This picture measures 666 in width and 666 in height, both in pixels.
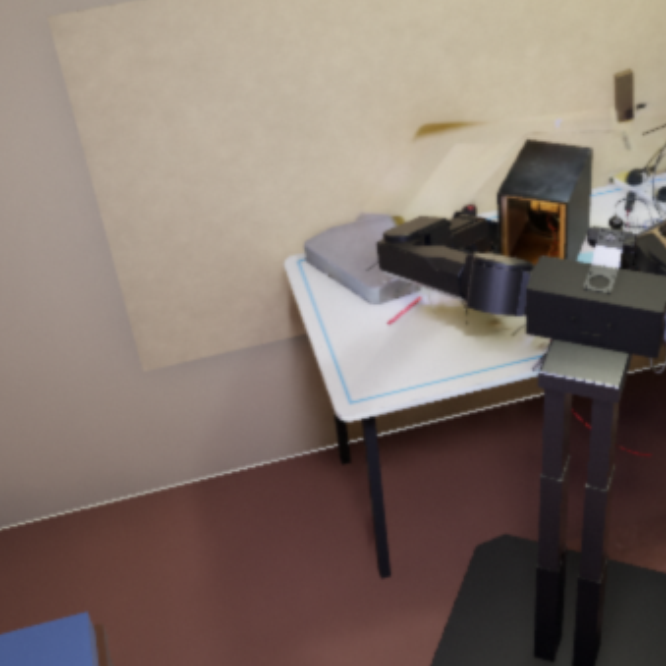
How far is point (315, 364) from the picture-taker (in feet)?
11.676

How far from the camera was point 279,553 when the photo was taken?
3499 millimetres

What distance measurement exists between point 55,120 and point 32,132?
0.209 ft

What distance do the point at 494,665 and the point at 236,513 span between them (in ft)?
3.457

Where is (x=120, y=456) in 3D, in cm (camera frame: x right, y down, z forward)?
(-63.8, 37.2, 360.6)

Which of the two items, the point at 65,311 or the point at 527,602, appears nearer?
the point at 527,602

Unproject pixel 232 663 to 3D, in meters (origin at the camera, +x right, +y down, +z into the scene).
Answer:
(-0.270, 0.892, 3.234)

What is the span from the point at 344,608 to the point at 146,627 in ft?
1.827

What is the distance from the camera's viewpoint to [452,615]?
2980mm

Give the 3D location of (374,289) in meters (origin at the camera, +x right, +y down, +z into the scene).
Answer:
(0.106, -0.111, 3.041)

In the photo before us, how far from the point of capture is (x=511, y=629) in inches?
115.47

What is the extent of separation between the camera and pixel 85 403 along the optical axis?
3.441 m

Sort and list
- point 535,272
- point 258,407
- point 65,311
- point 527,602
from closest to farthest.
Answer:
point 535,272
point 527,602
point 65,311
point 258,407

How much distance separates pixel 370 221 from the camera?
3.254 meters

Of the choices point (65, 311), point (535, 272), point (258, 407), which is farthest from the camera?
point (258, 407)

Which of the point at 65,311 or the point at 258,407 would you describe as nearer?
the point at 65,311

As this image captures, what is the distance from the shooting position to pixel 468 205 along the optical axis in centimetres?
331.1

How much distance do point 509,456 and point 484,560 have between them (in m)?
0.651

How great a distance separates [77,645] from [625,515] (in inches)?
64.53

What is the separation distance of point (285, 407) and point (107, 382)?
55.8 cm

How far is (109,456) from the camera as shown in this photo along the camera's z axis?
3595 millimetres

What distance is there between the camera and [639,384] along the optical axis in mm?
3876
